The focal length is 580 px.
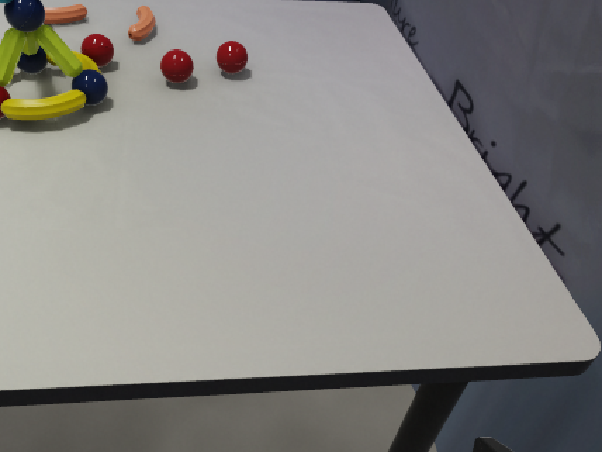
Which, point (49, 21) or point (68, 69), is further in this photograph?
point (49, 21)

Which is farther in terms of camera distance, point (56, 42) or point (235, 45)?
point (235, 45)

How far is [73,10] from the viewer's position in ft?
2.223

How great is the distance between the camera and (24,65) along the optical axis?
22.48 inches

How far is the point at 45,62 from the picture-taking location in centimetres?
58.4

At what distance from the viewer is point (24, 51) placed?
556mm

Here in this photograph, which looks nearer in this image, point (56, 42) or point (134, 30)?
point (56, 42)

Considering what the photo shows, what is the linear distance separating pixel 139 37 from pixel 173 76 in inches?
4.37

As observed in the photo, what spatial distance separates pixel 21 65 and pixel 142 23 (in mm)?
157

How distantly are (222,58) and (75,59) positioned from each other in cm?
15.7

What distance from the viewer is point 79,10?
68.2 centimetres

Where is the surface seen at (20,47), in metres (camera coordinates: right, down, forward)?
(-0.257, -0.164, 0.506)

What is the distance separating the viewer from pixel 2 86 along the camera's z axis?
513 mm

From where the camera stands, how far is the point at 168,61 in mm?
587

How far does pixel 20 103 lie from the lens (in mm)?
505

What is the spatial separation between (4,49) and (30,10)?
0.142ft

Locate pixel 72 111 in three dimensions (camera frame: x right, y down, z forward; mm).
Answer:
(-217, -109, 531)
